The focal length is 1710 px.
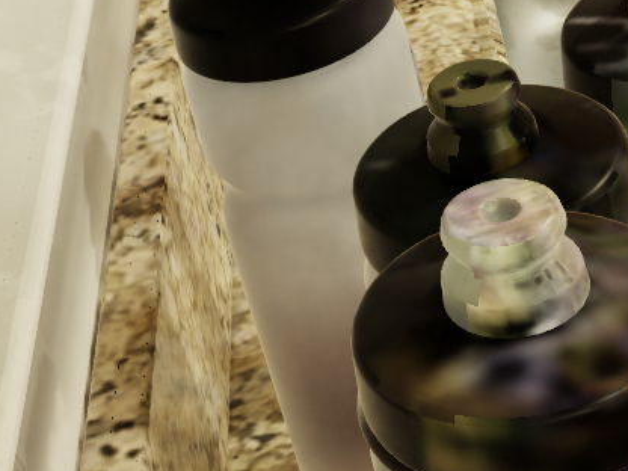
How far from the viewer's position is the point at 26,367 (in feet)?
1.366

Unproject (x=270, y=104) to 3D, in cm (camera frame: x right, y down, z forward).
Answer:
(-1.3, -3.8, 50.0)

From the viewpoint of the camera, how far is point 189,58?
0.508 metres

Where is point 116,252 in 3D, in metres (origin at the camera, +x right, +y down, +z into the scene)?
(-0.071, 0.006, 0.616)

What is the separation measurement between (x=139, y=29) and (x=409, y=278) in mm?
445

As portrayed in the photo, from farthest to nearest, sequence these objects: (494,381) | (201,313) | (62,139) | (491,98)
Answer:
(201,313)
(62,139)
(491,98)
(494,381)

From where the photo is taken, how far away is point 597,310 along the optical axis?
0.311 metres

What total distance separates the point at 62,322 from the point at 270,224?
0.093 meters

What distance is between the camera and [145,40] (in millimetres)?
745

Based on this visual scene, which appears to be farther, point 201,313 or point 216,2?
point 201,313

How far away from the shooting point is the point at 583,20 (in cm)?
47.4

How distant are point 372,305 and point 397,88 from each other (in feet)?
0.640

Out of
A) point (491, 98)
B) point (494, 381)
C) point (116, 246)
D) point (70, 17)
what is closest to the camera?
point (494, 381)

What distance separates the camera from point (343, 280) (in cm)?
53.5

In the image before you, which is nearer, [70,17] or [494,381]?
[494,381]

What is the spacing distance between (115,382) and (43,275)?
114 mm

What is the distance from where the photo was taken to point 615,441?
30.2cm

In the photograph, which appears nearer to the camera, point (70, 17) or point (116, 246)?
point (70, 17)

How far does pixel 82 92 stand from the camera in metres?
0.540

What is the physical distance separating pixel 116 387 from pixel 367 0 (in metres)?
0.153

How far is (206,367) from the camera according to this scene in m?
0.654

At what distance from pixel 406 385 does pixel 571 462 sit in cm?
3.2

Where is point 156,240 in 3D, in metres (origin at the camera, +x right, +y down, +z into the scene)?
(-0.057, 0.002, 0.617)
